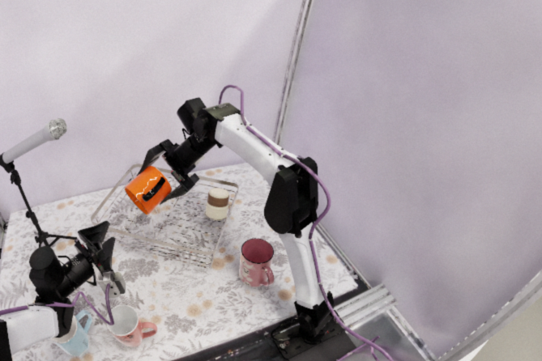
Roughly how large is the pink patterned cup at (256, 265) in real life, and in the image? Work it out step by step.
True span: about 13.7 cm
Opposite edges: (256, 238), (256, 286)
Span in the image = 286 - 238 = 48 px
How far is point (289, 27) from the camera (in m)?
0.95
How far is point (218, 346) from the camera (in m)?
0.70
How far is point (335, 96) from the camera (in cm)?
93.7
